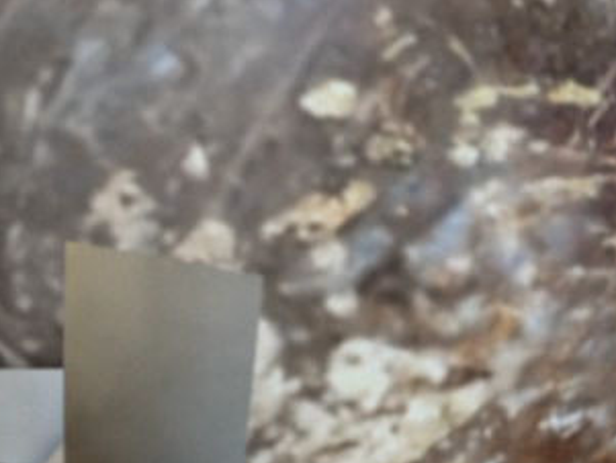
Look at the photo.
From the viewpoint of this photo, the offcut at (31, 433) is 145 mm away.
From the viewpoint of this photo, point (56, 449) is 147 mm away.
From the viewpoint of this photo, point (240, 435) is 72 mm away.
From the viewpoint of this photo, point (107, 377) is 71 mm away.
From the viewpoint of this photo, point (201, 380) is 72 mm away.
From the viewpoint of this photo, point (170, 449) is 72 mm away.
